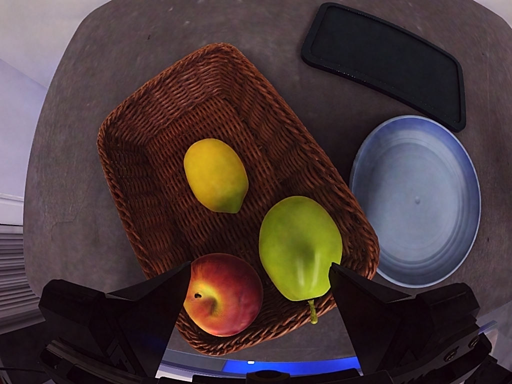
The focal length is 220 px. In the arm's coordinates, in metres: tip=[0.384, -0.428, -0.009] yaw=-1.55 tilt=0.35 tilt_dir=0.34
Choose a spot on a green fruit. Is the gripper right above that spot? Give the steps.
Green fruit: at (305, 246)
Where the gripper would land: (267, 263)
Offset right in the picture ≈ 0.027 m
Offset up in the picture ≈ 0.014 m
Picture right, in the arm's axes = (cos(yaw), sin(yaw)) = (cos(-1.55), sin(-1.55)) = (0.021, -1.000)
Picture up, in the arm's axes = (-sin(yaw), cos(yaw)) = (1.000, 0.021)
Move = offset right × picture right + offset up × picture up = 0.027 × (0.021, -1.000) + 0.014 × (1.000, 0.021) = (0.015, -0.027) m
Goal = tip + move = (0.384, -0.428) + (0.015, -0.027) = (0.399, -0.455) m
Length of the move = √(0.015² + (-0.027)²) = 0.031 m
Lined up (within 0.02 m)? 0.031 ≥ 0.02, so no
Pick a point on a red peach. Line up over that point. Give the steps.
Red peach: at (221, 297)
Where the gripper would land: (267, 263)
Offset right in the picture ≈ -0.034 m
Offset up in the picture ≈ -0.027 m
Picture right, in the arm's axes = (cos(yaw), sin(yaw)) = (cos(-1.55), sin(-1.55)) = (0.021, -1.000)
Picture up, in the arm's axes = (-sin(yaw), cos(yaw)) = (1.000, 0.021)
Move = offset right × picture right + offset up × picture up = -0.034 × (0.021, -1.000) + (-0.027) × (1.000, 0.021) = (-0.028, 0.033) m
Goal = tip + move = (0.384, -0.428) + (-0.028, 0.033) = (0.356, -0.395) m
Length of the move = √((-0.028)² + 0.033²) = 0.043 m
Lined up before the move (within 0.02 m)? 0.043 ≥ 0.02, so no
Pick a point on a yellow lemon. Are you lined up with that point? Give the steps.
Yellow lemon: at (217, 172)
Where the gripper would land: (267, 263)
Offset right in the picture ≈ -0.041 m
Offset up in the picture ≈ 0.072 m
Picture right, in the arm's axes = (cos(yaw), sin(yaw)) = (cos(-1.55), sin(-1.55)) = (0.021, -1.000)
Picture up, in the arm's axes = (-sin(yaw), cos(yaw)) = (1.000, 0.021)
Move = offset right × picture right + offset up × picture up = -0.041 × (0.021, -1.000) + 0.072 × (1.000, 0.021) = (0.071, 0.043) m
Goal = tip + move = (0.384, -0.428) + (0.071, 0.043) = (0.455, -0.385) m
Length of the move = √(0.071² + 0.043²) = 0.083 m
Lined up (within 0.02 m)? 0.083 ≥ 0.02, so no
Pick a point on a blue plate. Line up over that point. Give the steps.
Blue plate: at (443, 215)
Where the gripper would land: (267, 263)
Offset right in the picture ≈ 0.219 m
Offset up in the picture ≈ 0.030 m
Picture right, in the arm's axes = (cos(yaw), sin(yaw)) = (cos(-1.55), sin(-1.55)) = (0.021, -1.000)
Picture up, in the arm's axes = (-sin(yaw), cos(yaw)) = (1.000, 0.021)
Move = offset right × picture right + offset up × picture up = 0.219 × (0.021, -1.000) + 0.030 × (1.000, 0.021) = (0.035, -0.218) m
Goal = tip + move = (0.384, -0.428) + (0.035, -0.218) = (0.419, -0.646) m
Length of the move = √(0.035² + (-0.218)²) = 0.221 m
Lined up before the move (within 0.02 m)? 0.221 ≥ 0.02, so no
